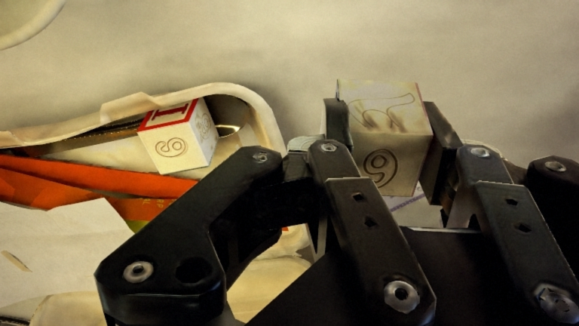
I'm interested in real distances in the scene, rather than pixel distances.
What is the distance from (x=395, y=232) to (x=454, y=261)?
15mm

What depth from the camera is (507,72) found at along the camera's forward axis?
0.25 meters

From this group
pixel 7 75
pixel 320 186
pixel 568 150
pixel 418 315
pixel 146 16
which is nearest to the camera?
pixel 418 315

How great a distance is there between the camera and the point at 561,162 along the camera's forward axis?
0.12 metres

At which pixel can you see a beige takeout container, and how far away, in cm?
[146, 103], 23.0 cm

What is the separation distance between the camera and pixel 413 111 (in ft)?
0.49

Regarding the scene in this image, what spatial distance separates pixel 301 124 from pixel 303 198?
0.501 feet

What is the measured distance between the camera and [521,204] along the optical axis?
0.10 m

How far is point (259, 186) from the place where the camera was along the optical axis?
0.370ft

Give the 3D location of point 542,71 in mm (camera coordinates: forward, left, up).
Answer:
(250, -144, 52)

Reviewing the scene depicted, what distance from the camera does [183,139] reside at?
0.750 ft

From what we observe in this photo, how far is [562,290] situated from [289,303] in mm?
47

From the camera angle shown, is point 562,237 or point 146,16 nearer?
point 562,237

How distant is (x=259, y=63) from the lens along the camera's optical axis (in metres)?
0.25

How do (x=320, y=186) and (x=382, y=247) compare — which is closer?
(x=382, y=247)

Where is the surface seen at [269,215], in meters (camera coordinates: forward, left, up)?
(0.123, 0.006, -0.015)

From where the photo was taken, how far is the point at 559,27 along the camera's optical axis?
0.23 meters

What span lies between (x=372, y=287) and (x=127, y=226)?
0.852ft
